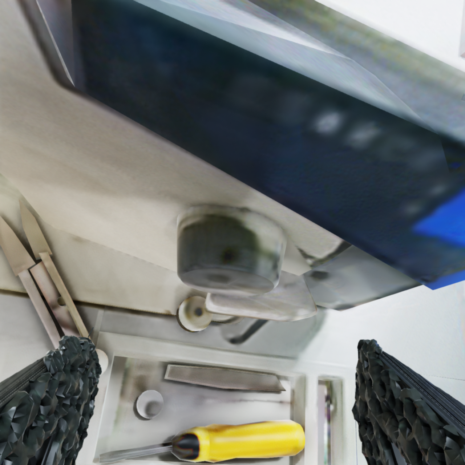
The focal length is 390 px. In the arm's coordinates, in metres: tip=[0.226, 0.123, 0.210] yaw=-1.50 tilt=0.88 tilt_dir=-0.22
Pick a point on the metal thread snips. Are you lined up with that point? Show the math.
Metal thread snips: pixel (49, 274)
Spot straight below the gripper: (137, 378)
Gap right in the image ≈ -0.063 m
Gap up in the image ≈ 0.060 m
Image right, in the arm's axes = (cos(yaw), sin(yaw)) = (cos(-1.50), sin(-1.50)) = (0.071, -0.997)
Image up, in the arm's axes = (-sin(yaw), cos(yaw)) = (0.997, 0.071)
Move = gap right × image right + gap up × image up = -0.063 × (0.071, -0.997) + 0.060 × (0.997, 0.071) = (0.055, 0.067) m
Goal = tip + move = (0.226, 0.123) + (0.055, 0.067) = (0.281, 0.190) m
Length of the move = √(0.055² + 0.067²) = 0.087 m
Lined up (within 0.02 m)? 0.087 ≥ 0.02, so no
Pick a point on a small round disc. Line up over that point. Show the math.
Small round disc: pixel (153, 408)
Spot straight below the gripper: (137, 378)
Gap right in the image ≈ 0.012 m
Gap up in the image ≈ -0.018 m
Image right, in the arm's axes = (cos(yaw), sin(yaw)) = (cos(-1.50), sin(-1.50)) = (0.071, -0.997)
Image up, in the arm's axes = (-sin(yaw), cos(yaw)) = (0.997, 0.071)
Move = gap right × image right + gap up × image up = 0.012 × (0.071, -0.997) + (-0.018) × (0.997, 0.071) = (-0.017, -0.013) m
Goal = tip + move = (0.226, 0.123) + (-0.017, -0.013) = (0.209, 0.110) m
Length of the move = √((-0.017)² + (-0.013)²) = 0.021 m
Lined up before moving (within 0.02 m)? 0.021 ≥ 0.02, so no
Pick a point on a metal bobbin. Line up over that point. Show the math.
Metal bobbin: pixel (192, 322)
Spot straight below the gripper: (137, 378)
Gap right in the image ≈ 0.030 m
Gap up in the image ≈ 0.035 m
Image right, in the arm's axes = (cos(yaw), sin(yaw)) = (cos(-1.50), sin(-1.50)) = (0.071, -0.997)
Image up, in the arm's axes = (-sin(yaw), cos(yaw)) = (0.997, 0.071)
Move = gap right × image right + gap up × image up = 0.030 × (0.071, -0.997) + 0.035 × (0.997, 0.071) = (0.037, -0.027) m
Goal = tip + move = (0.226, 0.123) + (0.037, -0.027) = (0.263, 0.096) m
Length of the move = √(0.037² + (-0.027)²) = 0.046 m
Lined up before moving (within 0.02 m)? 0.046 ≥ 0.02, so no
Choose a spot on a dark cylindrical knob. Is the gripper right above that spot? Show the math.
Dark cylindrical knob: pixel (225, 251)
Spot straight below the gripper: (137, 378)
Gap right in the image ≈ 0.015 m
Gap up in the image ≈ 0.047 m
Image right, in the arm's axes = (cos(yaw), sin(yaw)) = (cos(-1.50), sin(-1.50)) = (0.071, -0.997)
Image up, in the arm's axes = (-sin(yaw), cos(yaw)) = (0.997, 0.071)
Move = gap right × image right + gap up × image up = 0.015 × (0.071, -0.997) + 0.047 × (0.997, 0.071) = (0.048, -0.012) m
Goal = tip + move = (0.226, 0.123) + (0.048, -0.012) = (0.274, 0.111) m
Length of the move = √(0.048² + (-0.012)²) = 0.049 m
Lined up (within 0.02 m)? 0.049 ≥ 0.02, so no
